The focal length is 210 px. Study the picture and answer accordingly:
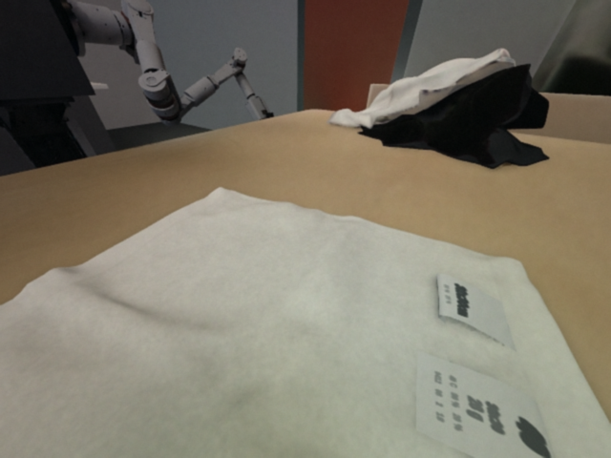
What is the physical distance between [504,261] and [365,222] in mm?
108

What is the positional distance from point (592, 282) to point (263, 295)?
0.240 m

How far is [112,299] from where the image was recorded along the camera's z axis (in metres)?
0.127

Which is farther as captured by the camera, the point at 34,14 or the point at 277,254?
the point at 34,14

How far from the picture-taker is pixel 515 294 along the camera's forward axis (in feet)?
0.452

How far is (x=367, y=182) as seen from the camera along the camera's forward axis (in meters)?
0.281

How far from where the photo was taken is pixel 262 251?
0.165 metres

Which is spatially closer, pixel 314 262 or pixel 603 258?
pixel 314 262

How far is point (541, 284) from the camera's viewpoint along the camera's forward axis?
0.149m

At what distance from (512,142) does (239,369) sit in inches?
19.73

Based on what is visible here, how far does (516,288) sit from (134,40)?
1.193 m

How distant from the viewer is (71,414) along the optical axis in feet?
0.281

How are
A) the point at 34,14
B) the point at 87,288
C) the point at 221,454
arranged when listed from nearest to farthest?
the point at 221,454, the point at 87,288, the point at 34,14

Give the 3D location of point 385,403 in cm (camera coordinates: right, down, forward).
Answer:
(3.6, 7.8, 9.2)

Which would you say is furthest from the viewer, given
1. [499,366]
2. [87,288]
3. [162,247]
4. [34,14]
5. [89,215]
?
[34,14]

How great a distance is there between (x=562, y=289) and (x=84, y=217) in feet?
1.332

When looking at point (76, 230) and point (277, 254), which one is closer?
point (277, 254)

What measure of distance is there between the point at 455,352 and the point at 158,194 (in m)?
0.302

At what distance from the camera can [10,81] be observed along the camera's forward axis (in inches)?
20.69

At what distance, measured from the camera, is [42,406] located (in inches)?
3.42

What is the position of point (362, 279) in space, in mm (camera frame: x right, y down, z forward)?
(40, 35, 144)

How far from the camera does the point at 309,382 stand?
0.309 ft

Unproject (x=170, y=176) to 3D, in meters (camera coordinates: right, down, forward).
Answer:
(-0.184, -0.072, 0.281)
